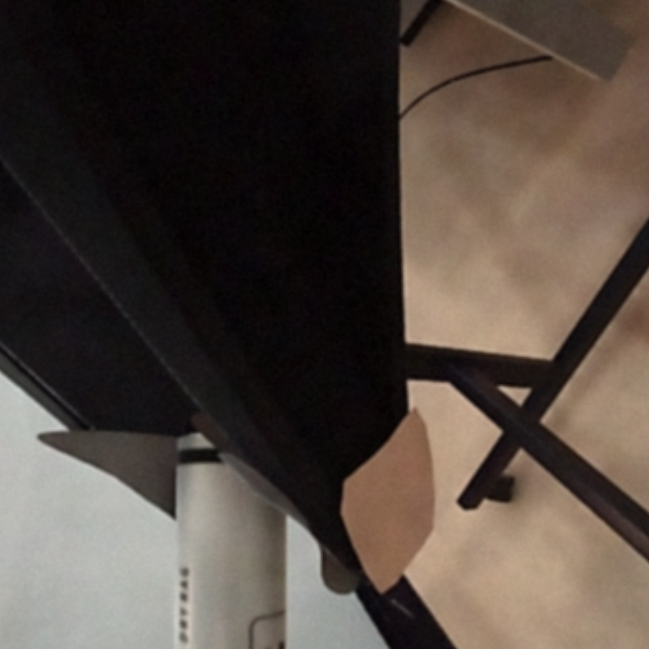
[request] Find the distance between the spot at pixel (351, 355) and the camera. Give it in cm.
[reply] 6.3 cm
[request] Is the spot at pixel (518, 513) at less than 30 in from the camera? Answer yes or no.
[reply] no
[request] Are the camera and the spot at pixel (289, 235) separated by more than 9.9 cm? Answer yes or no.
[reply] no
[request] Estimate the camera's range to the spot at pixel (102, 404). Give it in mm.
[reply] 84 mm
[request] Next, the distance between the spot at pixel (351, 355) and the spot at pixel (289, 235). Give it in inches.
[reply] 0.6 in
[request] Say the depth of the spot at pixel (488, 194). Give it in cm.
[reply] 111.5 cm
